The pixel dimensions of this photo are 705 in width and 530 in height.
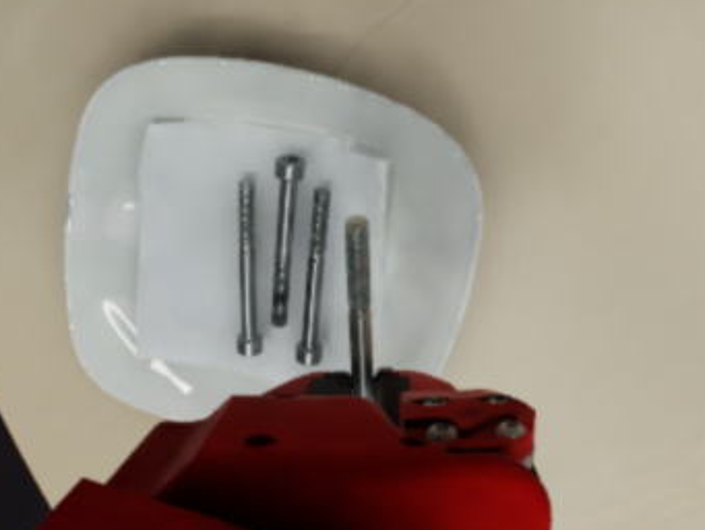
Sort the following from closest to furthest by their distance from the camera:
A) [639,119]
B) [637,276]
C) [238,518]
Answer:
[238,518]
[639,119]
[637,276]

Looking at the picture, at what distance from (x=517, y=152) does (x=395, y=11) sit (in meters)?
0.065

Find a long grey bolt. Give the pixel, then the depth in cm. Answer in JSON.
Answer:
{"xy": [356, 247], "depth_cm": 15.3}

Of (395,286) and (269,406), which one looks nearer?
(269,406)

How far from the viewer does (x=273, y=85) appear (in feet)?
0.651

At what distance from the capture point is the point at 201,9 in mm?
214

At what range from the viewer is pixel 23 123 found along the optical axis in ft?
0.782

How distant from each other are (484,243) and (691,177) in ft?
0.270

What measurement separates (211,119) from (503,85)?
9.9cm

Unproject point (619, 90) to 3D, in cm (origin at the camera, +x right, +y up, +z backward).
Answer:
(9.2, 6.1, -20.8)

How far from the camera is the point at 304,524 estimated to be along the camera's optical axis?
0.078m

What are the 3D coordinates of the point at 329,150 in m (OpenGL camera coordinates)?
(-0.008, 0.038, -0.213)

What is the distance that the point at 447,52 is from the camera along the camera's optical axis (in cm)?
21.1

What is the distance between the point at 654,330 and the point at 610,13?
0.411 feet

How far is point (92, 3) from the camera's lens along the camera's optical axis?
0.711 ft

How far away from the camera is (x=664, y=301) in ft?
0.777

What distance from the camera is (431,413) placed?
93mm
